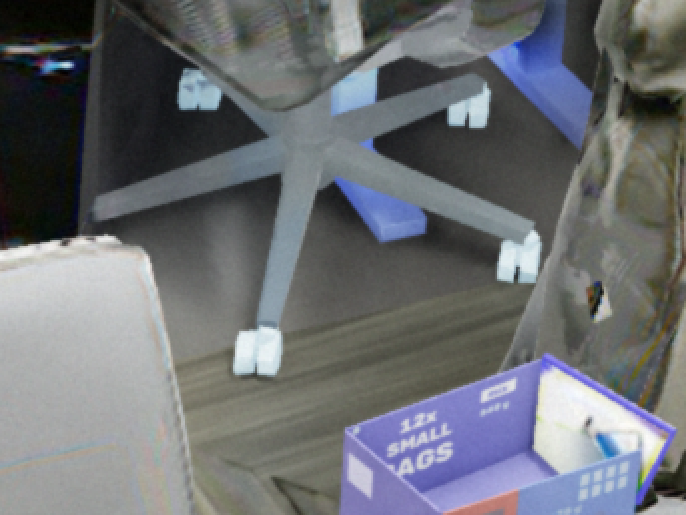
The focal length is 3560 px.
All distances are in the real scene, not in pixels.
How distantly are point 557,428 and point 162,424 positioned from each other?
1.144 feet

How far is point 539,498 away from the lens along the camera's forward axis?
9.852ft

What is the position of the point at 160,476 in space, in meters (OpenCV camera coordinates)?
(-0.161, 0.193, 3.147)

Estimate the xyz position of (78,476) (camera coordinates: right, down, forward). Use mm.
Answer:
(-232, 191, 3124)

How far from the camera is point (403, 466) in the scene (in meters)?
3.101

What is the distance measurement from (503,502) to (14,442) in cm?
43.7

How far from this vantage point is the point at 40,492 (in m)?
3.115

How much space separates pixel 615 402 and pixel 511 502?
161 millimetres

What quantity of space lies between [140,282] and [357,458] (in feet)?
0.838

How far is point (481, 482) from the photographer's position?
124.07 inches

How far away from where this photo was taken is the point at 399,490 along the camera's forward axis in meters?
2.994

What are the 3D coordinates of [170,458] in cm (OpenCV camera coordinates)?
(-15.2, 17.7, 314.6)

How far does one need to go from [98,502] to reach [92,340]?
0.146 m

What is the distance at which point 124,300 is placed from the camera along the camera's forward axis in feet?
10.205

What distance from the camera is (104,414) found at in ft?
10.236

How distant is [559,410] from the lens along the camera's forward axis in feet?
10.283

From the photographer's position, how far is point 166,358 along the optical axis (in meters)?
3.130
